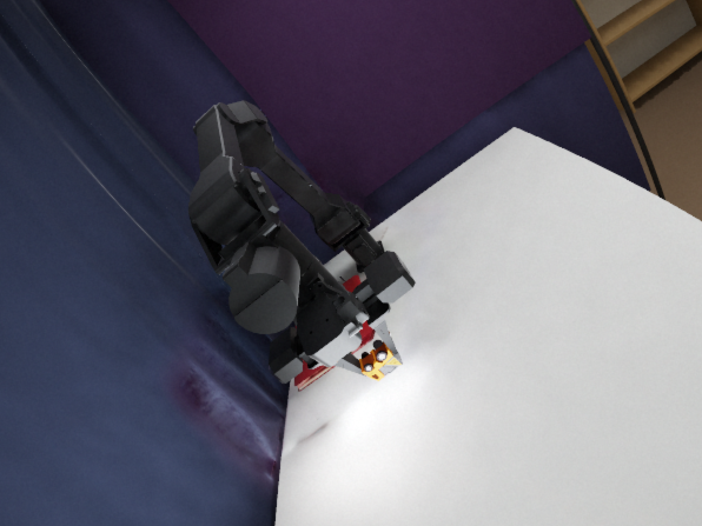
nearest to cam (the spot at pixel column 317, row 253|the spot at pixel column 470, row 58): the spot at pixel column 470, row 58
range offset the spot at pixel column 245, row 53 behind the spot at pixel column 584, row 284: 400 mm
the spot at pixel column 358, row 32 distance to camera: 819 mm
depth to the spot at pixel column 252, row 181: 394 mm
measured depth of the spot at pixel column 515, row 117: 912 mm
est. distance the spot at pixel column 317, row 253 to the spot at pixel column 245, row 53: 494 mm
